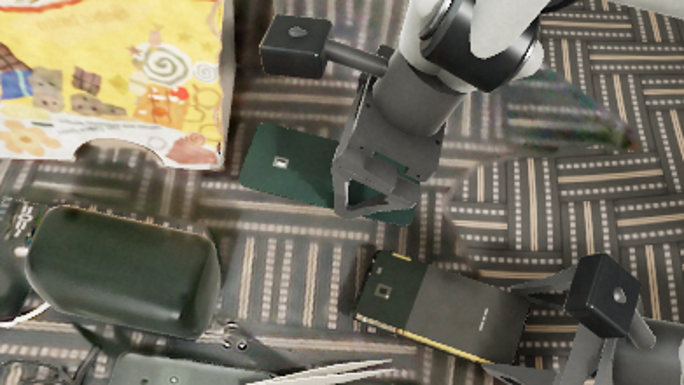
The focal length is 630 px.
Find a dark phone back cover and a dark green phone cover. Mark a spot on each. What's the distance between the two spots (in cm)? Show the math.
Dark phone back cover: pixel (485, 329), depth ≈ 52.2 cm
Dark green phone cover: pixel (307, 177), depth ≈ 52.3 cm
Offset in the image plane ≈ 19.4 cm
Depth offset = 52.3 - 52.2 = 0.1 cm
Straight-line distance = sqrt(offset in the image plane^2 + depth offset^2) = sqrt(19.4^2 + 0.1^2) = 19.4 cm
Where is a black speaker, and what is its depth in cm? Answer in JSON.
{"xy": [65, 247], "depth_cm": 43.6}
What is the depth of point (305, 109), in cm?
63.5
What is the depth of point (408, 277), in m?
0.538
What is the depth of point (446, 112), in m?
0.435
